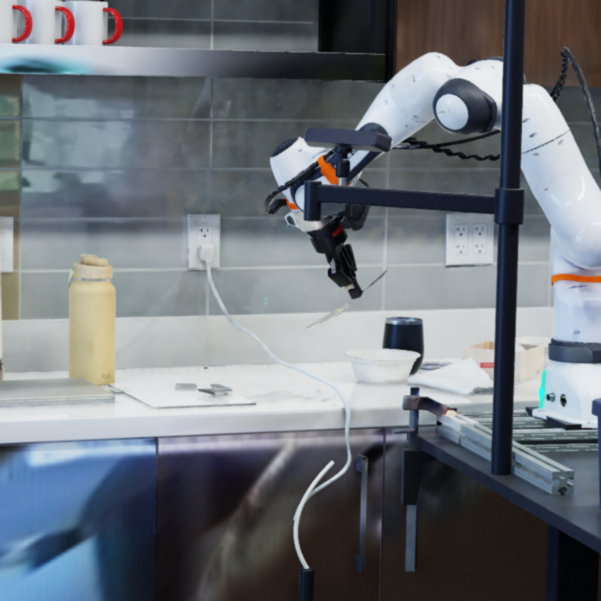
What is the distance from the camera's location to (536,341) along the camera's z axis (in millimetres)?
4849

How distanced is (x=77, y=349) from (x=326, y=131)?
0.718 meters

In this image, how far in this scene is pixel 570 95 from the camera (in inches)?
194.70

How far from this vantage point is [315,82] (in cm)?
472.8

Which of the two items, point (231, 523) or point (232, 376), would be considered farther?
point (232, 376)

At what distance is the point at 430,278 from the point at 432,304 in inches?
2.26

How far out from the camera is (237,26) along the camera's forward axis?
4653 mm

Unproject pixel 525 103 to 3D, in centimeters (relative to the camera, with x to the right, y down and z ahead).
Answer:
(40.8, -35.7, 403.8)

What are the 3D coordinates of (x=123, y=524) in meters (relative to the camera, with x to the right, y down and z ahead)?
(-0.323, 0.408, 4.054)

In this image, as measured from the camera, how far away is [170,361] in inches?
183.60

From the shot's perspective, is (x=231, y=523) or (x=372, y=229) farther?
(x=372, y=229)

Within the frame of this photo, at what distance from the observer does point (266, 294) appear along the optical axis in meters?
4.742

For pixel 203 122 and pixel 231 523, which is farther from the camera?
pixel 203 122

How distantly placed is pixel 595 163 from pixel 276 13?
0.827 meters

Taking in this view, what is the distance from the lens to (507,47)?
367.9 centimetres

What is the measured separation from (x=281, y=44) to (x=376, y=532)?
43.22 inches

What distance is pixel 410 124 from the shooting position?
419.8cm
